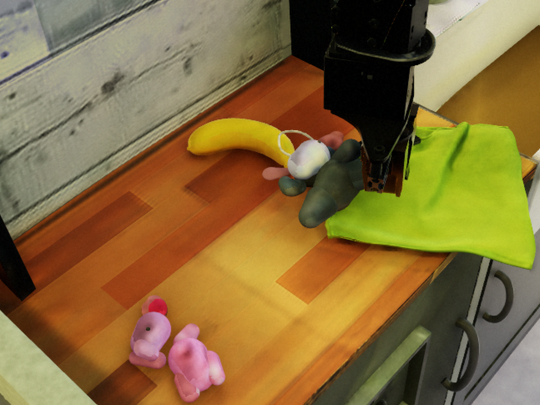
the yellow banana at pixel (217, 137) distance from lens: 56.7 centimeters
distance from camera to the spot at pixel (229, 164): 57.3 centimeters
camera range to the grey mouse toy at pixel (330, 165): 47.7 centimeters
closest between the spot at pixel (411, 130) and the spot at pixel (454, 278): the spot at pixel (411, 130)
